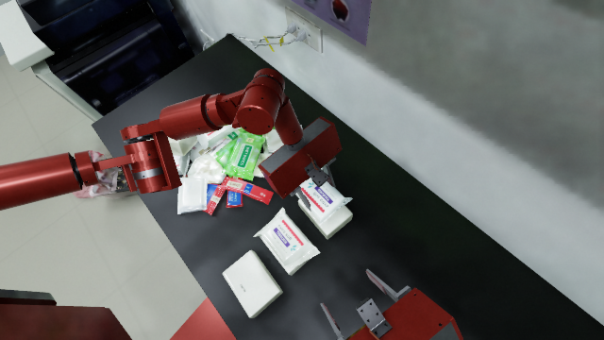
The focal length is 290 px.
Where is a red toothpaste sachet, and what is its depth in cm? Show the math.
Location: (253, 193)
Endpoints: (223, 181), (270, 198)
Size in pixels = sqrt((270 - 223)**2 + (198 - 181)**2) = 50 px
Real size ~ 14.7 cm
Depth = focal length * real size / size in pixels = 290 * 14.7 / 50 = 85.3 cm
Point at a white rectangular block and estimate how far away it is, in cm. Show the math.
Location: (251, 291)
Endpoints: (236, 261), (267, 305)
Size in pixels = sqrt((267 - 236)**2 + (305 - 261)**2) = 54 px
Real size ~ 12.3 cm
Depth = focal length * real size / size in pixels = 290 * 12.3 / 54 = 66.1 cm
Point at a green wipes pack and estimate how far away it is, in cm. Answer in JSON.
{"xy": [228, 147], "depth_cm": 86.7}
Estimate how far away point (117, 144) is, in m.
0.935
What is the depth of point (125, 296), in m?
1.444
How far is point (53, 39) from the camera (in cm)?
108.1
